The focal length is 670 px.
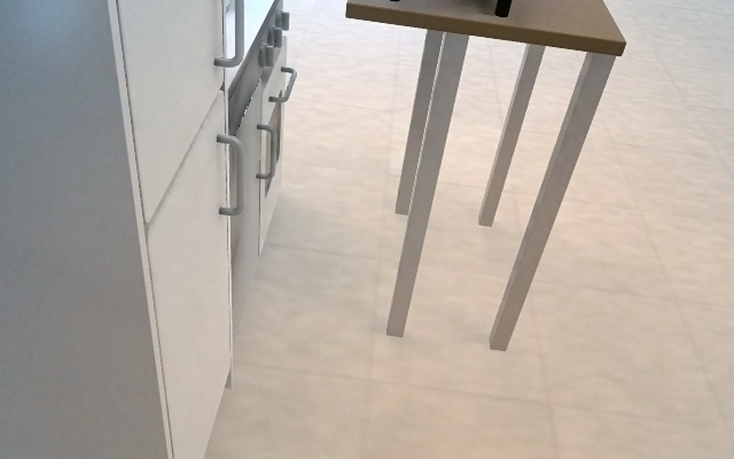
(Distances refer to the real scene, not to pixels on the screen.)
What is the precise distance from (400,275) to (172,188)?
583mm

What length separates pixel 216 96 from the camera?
28.37 inches

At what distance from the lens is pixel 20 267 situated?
549 mm

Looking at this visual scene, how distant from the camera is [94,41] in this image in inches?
16.47

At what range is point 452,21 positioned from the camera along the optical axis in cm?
83.3

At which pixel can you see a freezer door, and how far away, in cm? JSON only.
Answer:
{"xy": [163, 49], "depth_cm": 51.5}

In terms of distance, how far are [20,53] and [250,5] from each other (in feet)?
2.16

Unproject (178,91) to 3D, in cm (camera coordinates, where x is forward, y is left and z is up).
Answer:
(56.9, 16.1, 11.8)

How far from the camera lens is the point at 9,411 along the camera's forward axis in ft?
2.23

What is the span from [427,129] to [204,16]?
40.2 cm

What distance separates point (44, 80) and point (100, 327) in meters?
0.24

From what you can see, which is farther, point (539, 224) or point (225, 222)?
point (539, 224)

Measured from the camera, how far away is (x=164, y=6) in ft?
1.65

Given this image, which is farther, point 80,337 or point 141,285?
point 80,337

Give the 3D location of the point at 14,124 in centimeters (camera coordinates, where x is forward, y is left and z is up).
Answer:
(46.2, 24.4, 7.3)

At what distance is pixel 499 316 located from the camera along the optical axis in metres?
1.17

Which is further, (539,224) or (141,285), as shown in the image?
(539,224)

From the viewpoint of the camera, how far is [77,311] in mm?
578
